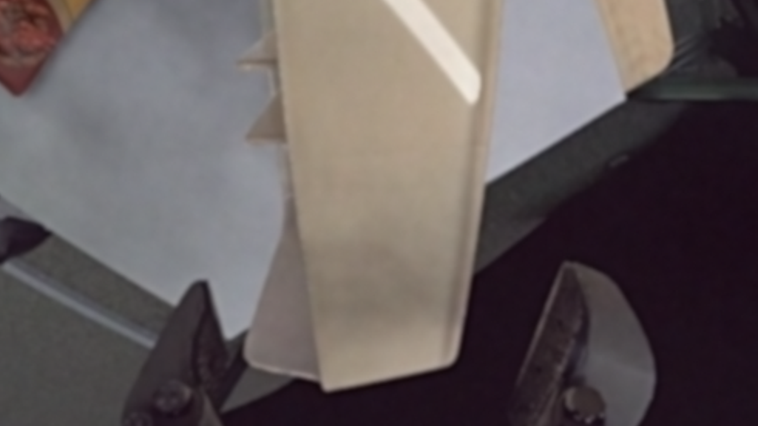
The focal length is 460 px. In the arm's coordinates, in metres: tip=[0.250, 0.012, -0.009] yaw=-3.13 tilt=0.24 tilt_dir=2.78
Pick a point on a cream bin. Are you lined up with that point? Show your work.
Cream bin: at (377, 212)
Spot straight below the gripper: (376, 267)
Error right in the image ≈ 0.000 m
Error up in the image ≈ 0.019 m
Image right, in the arm's axes = (cos(yaw), sin(yaw)) = (cos(-3.13), sin(-3.13)) = (-1.000, -0.012)
Image up, in the arm's axes = (-sin(yaw), cos(yaw)) = (0.012, -1.000)
Move = error right × image right + error up × image up = 0.000 × (-1.000, -0.012) + 0.019 × (0.012, -1.000) = (0.000, -0.019) m
New position = tip + move = (0.250, 0.012) + (0.000, -0.019) = (0.250, -0.007) m
Length of the move = √(0.000² + (-0.019)²) = 0.019 m
Lined up (within 0.02 m)? 0.019 < 0.02, so yes
